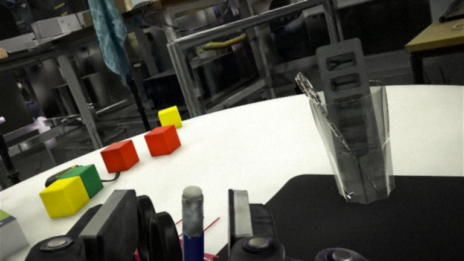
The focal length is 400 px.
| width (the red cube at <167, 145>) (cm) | 7 |
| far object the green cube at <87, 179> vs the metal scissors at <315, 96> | green cube |
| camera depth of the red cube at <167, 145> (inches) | 32 |
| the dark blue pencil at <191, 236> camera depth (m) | 0.13 |
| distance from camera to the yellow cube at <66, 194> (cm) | 64 |
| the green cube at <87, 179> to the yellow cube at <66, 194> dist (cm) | 6 |
